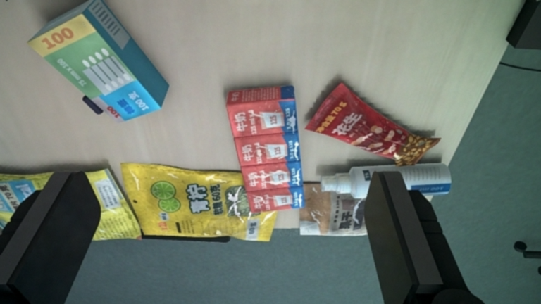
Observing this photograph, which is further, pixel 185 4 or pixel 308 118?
pixel 308 118

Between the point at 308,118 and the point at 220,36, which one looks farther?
the point at 308,118

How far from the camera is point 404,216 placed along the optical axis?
0.302ft

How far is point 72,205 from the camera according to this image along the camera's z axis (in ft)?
0.333

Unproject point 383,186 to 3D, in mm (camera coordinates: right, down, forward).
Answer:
(31, 9, 100)

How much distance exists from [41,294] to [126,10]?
35.3 cm

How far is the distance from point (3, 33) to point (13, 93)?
81 mm

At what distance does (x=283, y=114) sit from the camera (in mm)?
429

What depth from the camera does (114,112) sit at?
1.334 ft

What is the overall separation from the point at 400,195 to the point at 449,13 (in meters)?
0.354

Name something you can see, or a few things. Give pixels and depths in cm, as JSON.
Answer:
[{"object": "red snack bag", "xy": [372, 138], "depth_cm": 45.8}, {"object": "yellow bag", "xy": [199, 195], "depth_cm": 55.2}]

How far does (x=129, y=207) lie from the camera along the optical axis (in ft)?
1.875

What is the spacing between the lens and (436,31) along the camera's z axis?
0.391 meters

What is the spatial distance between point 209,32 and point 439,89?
27.9cm

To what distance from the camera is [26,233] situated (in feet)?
0.289

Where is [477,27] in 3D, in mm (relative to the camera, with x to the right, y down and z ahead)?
(220, -132, 389)

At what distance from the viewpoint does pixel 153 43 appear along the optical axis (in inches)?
15.79

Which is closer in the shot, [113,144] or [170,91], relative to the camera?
[170,91]
